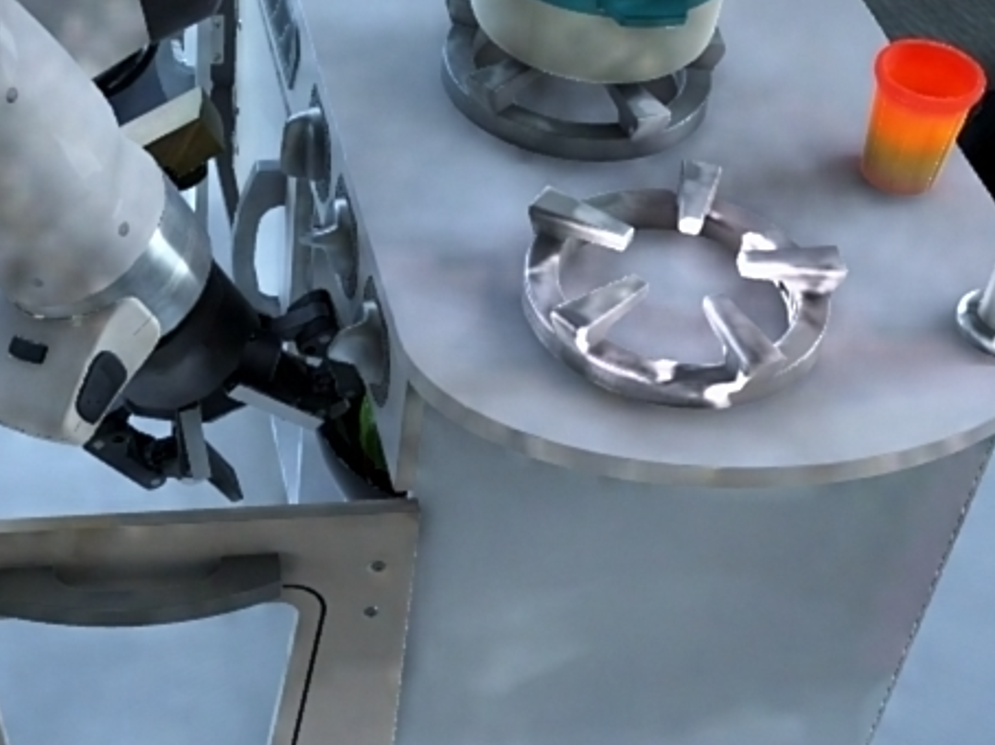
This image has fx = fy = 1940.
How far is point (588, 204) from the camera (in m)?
0.86
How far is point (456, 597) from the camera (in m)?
0.93
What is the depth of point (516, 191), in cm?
88.4
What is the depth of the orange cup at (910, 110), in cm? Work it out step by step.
Real size ≈ 7.1 cm
Edges: (874, 185), (944, 44)
Size in the image = sqrt((944 - 874)^2 + (185 - 44)^2) = 157 px
Depth = focal length * real size / size in the image = 1940 * 7.1 / 157 = 87.7 cm
